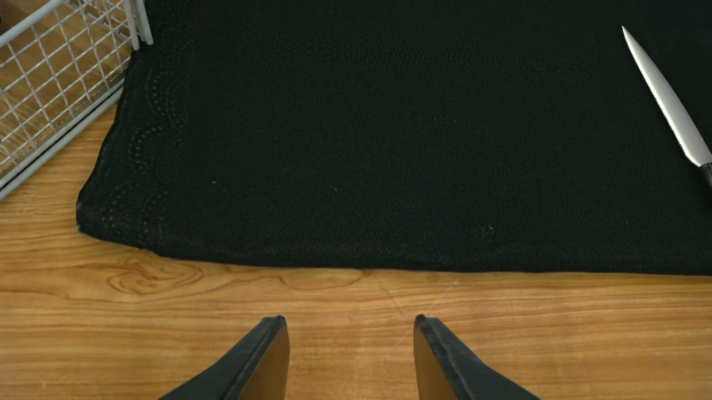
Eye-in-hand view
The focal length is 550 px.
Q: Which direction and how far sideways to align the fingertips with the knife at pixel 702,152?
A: Just about 22.9 centimetres right.
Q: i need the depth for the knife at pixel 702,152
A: About 35.8 centimetres from the camera.
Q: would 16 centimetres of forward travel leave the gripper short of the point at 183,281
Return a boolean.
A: false
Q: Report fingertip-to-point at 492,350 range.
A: About 17.4 centimetres straight-line.
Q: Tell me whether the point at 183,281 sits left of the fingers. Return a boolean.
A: true
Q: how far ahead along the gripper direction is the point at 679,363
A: Approx. 7.3 centimetres.
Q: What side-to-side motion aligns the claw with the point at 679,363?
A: I'd say 17.9 centimetres right.
